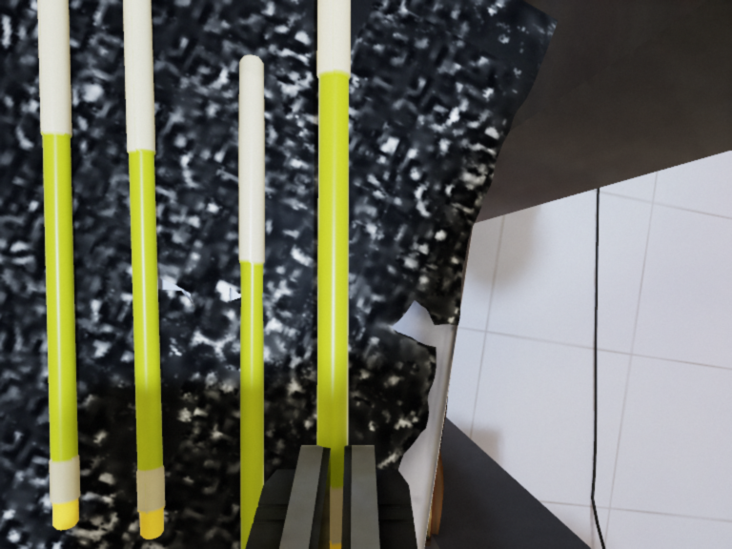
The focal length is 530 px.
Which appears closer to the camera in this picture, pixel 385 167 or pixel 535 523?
pixel 385 167

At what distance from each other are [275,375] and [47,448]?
6.9 cm

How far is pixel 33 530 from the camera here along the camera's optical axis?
156mm

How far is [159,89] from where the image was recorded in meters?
0.161

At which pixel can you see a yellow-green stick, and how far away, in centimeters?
(150,398), 15.5 centimeters

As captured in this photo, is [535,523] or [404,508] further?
[535,523]

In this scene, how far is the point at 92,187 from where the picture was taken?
15.8 centimetres

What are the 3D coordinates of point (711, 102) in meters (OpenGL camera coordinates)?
(0.193, 0.096, -0.298)

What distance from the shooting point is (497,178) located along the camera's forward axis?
0.551m

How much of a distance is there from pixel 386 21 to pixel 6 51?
0.113 metres

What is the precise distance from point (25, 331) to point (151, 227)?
0.048 m

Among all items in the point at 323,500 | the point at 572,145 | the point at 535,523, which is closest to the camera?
the point at 323,500

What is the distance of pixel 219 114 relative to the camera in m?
0.163

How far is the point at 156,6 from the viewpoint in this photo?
6.33 inches

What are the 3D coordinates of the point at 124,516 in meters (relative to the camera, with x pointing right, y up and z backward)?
(-0.072, -0.072, -0.159)

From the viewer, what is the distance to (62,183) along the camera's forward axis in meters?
0.152

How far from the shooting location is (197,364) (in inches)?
6.39
